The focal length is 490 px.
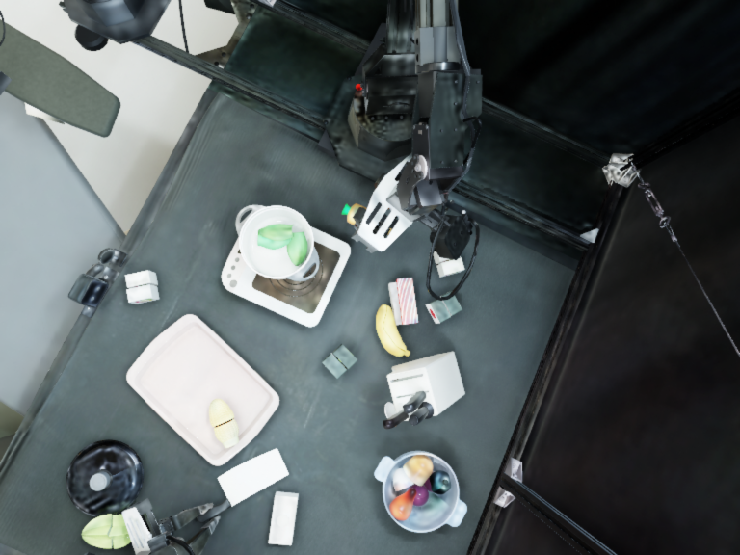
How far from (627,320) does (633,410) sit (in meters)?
0.15

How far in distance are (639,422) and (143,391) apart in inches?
28.20

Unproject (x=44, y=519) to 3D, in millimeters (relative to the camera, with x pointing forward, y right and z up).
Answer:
(755, -505, -377)

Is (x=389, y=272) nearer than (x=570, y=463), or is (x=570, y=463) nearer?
(x=570, y=463)

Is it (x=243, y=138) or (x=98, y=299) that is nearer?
(x=98, y=299)

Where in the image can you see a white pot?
(263, 264)

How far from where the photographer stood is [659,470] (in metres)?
0.52

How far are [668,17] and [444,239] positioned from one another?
1.221 feet

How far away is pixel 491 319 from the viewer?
0.86m

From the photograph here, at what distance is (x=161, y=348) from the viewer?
31.20 inches

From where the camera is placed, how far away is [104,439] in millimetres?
777

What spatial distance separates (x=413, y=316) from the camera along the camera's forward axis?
0.81 metres

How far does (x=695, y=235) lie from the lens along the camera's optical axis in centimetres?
63.8

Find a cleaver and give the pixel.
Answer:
(257, 473)

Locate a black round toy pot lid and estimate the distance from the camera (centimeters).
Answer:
(98, 490), 74.0 centimeters

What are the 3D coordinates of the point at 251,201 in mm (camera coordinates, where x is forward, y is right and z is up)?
(846, -207, 132)

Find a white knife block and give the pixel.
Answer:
(447,376)

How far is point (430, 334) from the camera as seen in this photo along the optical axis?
843mm

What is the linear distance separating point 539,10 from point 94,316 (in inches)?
32.59

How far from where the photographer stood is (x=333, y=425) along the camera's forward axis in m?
0.81
